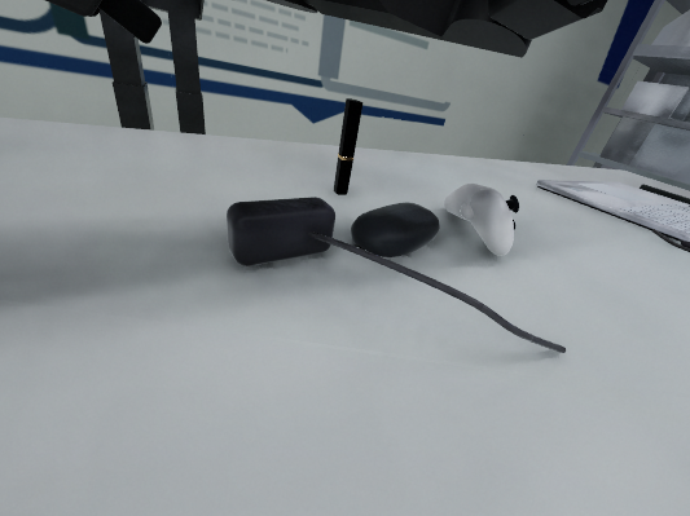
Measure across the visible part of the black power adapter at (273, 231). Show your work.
Actual size ≈ 7.0 cm
Endpoints: (227, 234), (333, 228)
Size in the image = √((333 - 227)² + (234 - 228)²) = 106 px
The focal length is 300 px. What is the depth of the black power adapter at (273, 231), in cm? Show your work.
Depth = focal length · actual size / size in the image = 300 · 7.0 / 106 = 19.8 cm
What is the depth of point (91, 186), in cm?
25.2
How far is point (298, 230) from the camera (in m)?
0.203
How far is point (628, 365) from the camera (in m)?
0.193
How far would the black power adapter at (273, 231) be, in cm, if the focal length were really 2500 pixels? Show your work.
Depth = focal length · actual size / size in the image = 2500 · 7.0 / 106 = 165.1 cm
